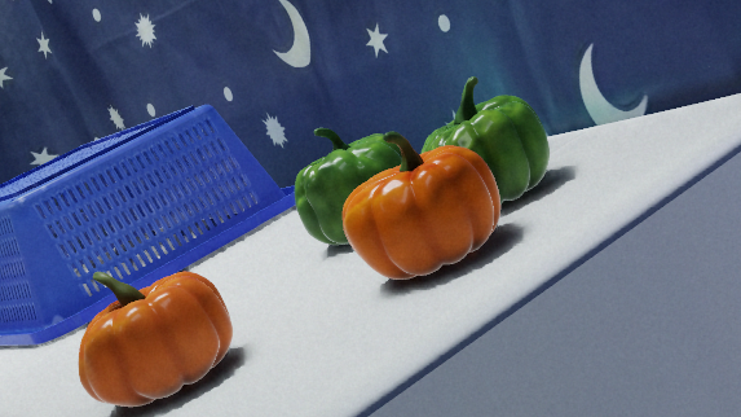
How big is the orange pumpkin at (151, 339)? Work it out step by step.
Actual span: about 7.7 cm
Endpoints: (81, 339), (232, 339)
Span in the image = 232 - 81 = 151 px
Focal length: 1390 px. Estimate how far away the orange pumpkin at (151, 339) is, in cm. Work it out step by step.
Depth = focal length * actual span / span in the image = 1390 * 7.7 / 151 = 70.9 cm
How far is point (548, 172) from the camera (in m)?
0.84
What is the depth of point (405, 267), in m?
0.71
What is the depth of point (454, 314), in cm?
63.3
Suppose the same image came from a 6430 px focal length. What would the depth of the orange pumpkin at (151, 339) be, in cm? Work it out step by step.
Depth = focal length * actual span / span in the image = 6430 * 7.7 / 151 = 327.9 cm
